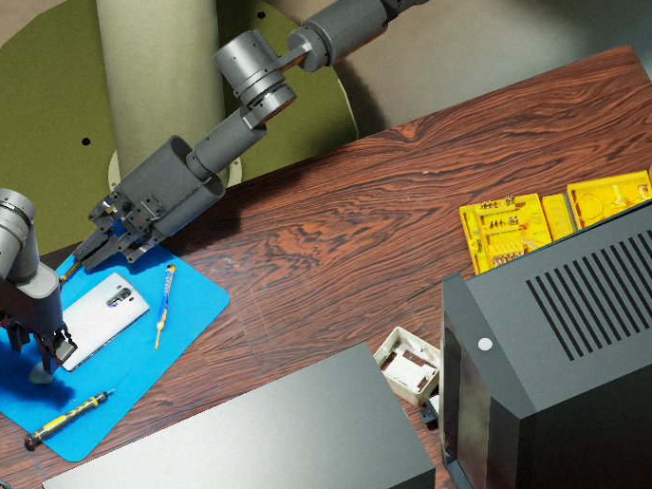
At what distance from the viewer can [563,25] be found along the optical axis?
553.9 centimetres

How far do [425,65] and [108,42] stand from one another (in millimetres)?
989

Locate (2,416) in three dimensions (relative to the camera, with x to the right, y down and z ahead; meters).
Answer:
(-0.404, 0.214, 4.363)

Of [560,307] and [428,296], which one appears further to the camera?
[428,296]

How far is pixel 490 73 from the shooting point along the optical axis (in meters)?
5.496

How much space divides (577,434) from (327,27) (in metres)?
0.635

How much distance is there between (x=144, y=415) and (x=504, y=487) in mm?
518

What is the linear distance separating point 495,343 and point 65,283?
589mm

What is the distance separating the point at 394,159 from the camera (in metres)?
4.544

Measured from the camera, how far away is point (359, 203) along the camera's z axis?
4511 mm

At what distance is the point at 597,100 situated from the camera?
4585mm

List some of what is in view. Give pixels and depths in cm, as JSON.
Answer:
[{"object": "cream switch box", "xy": [408, 381], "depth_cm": 437.5}, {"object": "phone back cover", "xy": [90, 312], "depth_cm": 441.9}]

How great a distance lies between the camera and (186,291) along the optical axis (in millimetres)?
4446

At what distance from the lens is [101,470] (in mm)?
3870

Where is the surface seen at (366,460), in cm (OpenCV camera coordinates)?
(4.5, 24.0, 387.0)

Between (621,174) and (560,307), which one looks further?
(621,174)

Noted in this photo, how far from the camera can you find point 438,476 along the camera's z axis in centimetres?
431.1

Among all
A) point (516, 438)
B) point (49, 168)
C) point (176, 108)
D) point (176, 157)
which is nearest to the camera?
point (516, 438)
